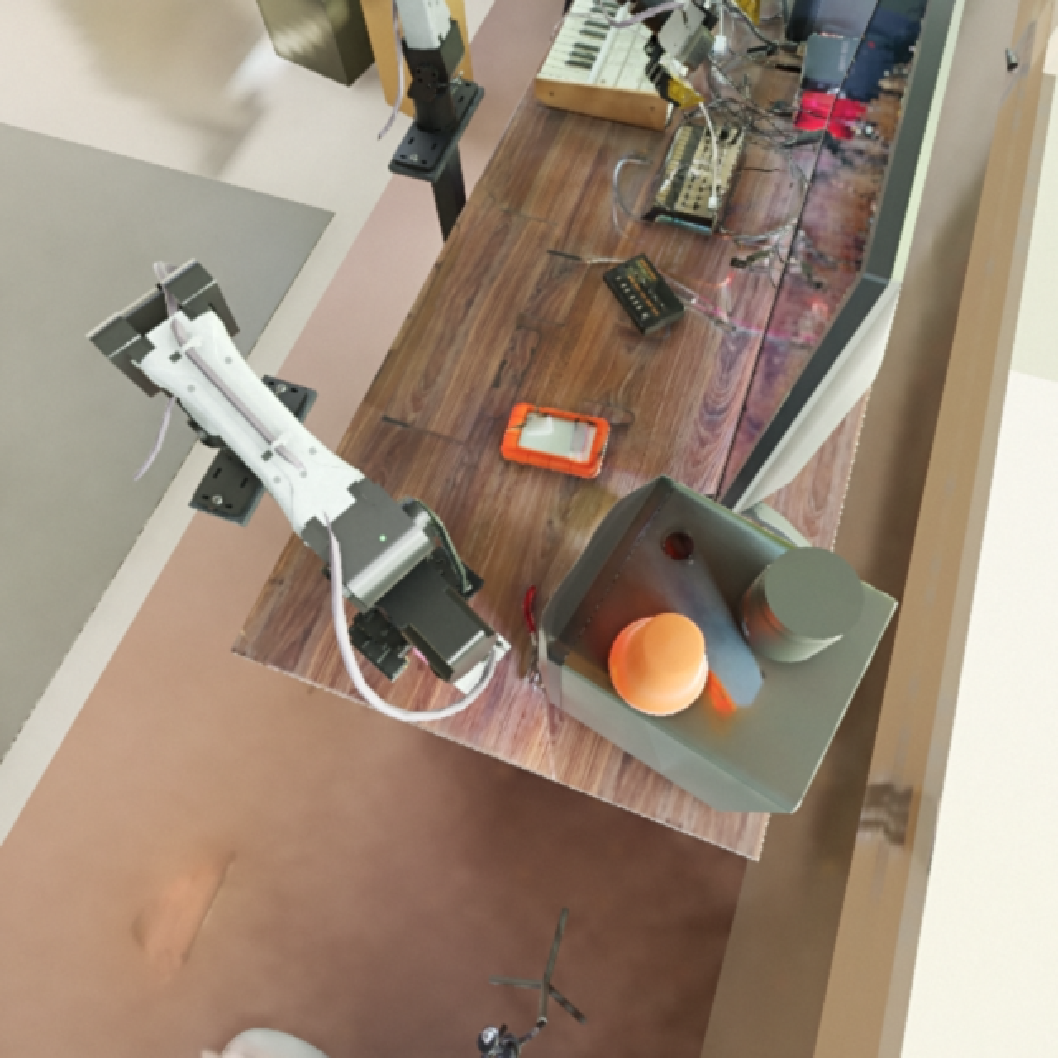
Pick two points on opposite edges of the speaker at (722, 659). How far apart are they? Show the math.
Physical size ≈ 23.7 cm
Opposite edges: (566, 575), (839, 723)
Size in the image = √((839 - 566)² + (723 - 575)²) = 311 px
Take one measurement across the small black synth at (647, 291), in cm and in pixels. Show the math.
Physical size ≈ 7.1 cm
Opposite edges: (624, 308), (664, 280)
Size in the image = √((664 - 624)² + (308 - 280)²) = 49 px
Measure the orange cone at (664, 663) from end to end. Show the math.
Physical size ≈ 7.1 cm
Opposite edges: (610, 663), (705, 663)
Size in the image = 705 - 610 = 95 px
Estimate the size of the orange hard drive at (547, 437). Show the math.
Physical size ≈ 12.9 cm
Opposite edges: (507, 429), (604, 450)
Size in the image = √((604 - 507)² + (450 - 429)²) = 99 px
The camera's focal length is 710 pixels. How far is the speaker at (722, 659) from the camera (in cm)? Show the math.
Distance from the camera = focal length × physical size / size in the image = 710 × 23.7 / 311 = 54.1 cm
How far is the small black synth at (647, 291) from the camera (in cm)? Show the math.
Distance from the camera = focal length × physical size / size in the image = 710 × 7.1 / 49 = 102.9 cm
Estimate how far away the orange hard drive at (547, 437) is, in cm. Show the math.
Distance from the camera = focal length × physical size / size in the image = 710 × 12.9 / 99 = 92.5 cm
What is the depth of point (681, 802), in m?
0.767
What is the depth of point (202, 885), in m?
1.460
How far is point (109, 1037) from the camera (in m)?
1.368
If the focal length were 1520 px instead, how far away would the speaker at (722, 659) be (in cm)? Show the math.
Distance from the camera = focal length × physical size / size in the image = 1520 × 23.7 / 311 = 115.8 cm
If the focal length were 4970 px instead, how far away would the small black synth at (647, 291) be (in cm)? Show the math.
Distance from the camera = focal length × physical size / size in the image = 4970 × 7.1 / 49 = 720.1 cm
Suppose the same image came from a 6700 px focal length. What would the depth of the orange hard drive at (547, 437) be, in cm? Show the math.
Distance from the camera = focal length × physical size / size in the image = 6700 × 12.9 / 99 = 873.0 cm
